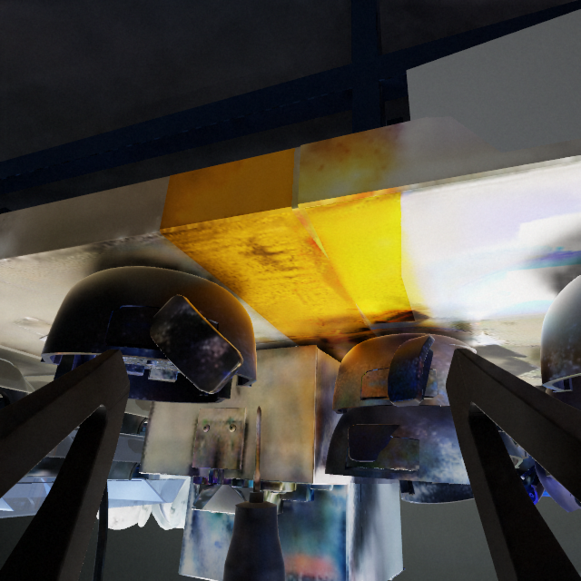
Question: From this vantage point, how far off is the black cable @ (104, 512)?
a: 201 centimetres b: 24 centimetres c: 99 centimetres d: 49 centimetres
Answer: b

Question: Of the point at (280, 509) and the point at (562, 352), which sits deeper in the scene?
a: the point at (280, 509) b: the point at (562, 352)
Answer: a

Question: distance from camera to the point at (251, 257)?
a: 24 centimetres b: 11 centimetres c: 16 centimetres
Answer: c

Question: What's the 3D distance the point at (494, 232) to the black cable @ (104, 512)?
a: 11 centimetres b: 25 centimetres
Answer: b

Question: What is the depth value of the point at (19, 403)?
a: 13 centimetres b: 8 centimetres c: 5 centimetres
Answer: b

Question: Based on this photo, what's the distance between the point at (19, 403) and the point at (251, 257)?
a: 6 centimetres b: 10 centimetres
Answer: b

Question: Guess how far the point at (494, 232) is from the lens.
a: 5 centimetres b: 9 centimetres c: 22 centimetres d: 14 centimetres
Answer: d

